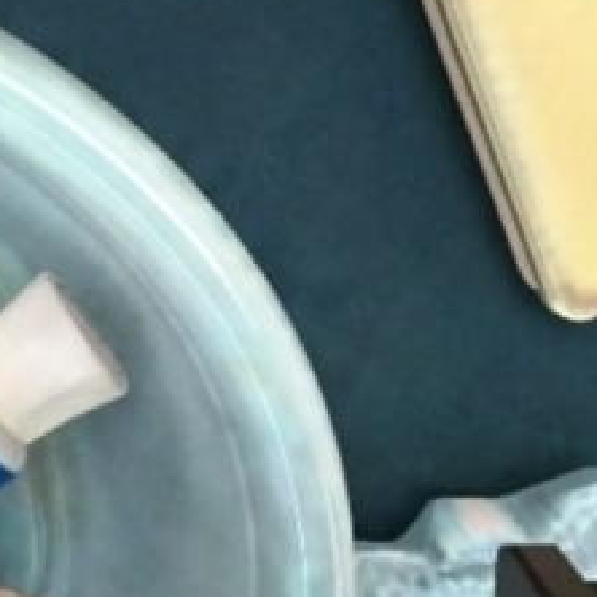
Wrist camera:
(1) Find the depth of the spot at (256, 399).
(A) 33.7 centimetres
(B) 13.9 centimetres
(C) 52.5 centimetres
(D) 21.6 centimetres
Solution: D
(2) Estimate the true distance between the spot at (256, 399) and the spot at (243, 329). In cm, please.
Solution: 1.4 centimetres
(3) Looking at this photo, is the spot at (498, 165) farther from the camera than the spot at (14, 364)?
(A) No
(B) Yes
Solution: B
